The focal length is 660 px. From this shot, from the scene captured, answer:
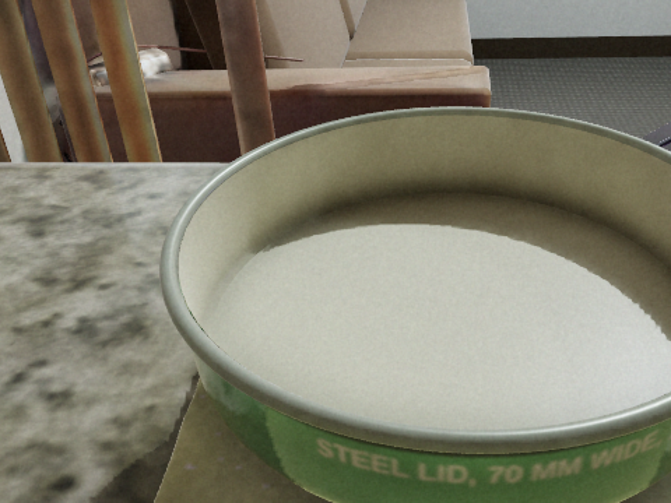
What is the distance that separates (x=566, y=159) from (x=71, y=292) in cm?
10.2

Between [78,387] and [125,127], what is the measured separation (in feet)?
1.817

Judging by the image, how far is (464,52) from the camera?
1.913 meters

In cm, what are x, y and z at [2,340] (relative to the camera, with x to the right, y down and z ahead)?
(-6.4, 1.7, 13.1)

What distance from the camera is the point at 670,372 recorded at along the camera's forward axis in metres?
0.079

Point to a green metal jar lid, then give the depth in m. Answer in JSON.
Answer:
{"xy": [380, 260], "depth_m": 0.103}

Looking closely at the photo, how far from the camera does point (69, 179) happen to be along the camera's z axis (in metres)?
0.189

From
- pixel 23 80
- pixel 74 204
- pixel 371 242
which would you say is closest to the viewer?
pixel 371 242

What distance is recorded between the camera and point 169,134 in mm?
1097

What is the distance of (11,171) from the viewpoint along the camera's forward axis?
19.6cm

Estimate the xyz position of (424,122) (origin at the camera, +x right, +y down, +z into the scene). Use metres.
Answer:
(0.015, -0.022, 0.114)

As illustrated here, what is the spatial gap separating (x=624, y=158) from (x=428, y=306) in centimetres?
3.9

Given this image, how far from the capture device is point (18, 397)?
0.387 feet

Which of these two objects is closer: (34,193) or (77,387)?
(77,387)

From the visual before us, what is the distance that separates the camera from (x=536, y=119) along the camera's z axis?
0.108 metres

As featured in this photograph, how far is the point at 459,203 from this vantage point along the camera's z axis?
0.382ft

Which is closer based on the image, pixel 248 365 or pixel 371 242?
pixel 248 365

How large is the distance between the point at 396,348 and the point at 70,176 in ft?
0.446
